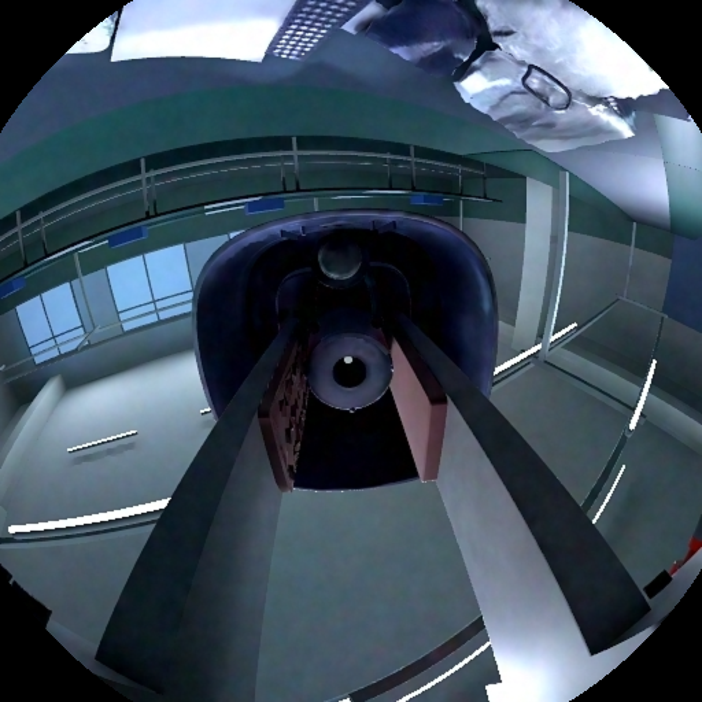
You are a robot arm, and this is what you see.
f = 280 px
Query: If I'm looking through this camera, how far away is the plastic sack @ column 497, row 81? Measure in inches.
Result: 9.8
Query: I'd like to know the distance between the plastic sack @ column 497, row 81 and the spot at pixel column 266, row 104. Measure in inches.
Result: 19.3
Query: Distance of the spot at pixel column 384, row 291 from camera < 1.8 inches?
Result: No.
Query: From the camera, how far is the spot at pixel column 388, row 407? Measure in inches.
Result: 4.9
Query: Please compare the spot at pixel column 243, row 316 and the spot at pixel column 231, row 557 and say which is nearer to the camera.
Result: spot at pixel column 231, row 557
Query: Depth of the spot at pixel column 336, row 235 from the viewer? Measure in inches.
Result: 3.0
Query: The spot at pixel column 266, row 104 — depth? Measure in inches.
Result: 18.1
